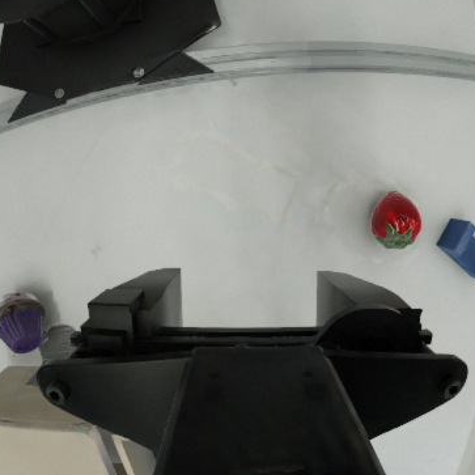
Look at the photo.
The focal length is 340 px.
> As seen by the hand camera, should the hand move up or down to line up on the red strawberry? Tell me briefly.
Go up to aim at the red strawberry.
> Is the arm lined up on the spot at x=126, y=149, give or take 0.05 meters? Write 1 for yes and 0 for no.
0
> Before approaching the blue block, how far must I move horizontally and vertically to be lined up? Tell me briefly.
I'd say 0.177 meters right and 0.003 meters up.
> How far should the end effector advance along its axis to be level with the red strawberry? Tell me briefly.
Close to 0.099 meters.
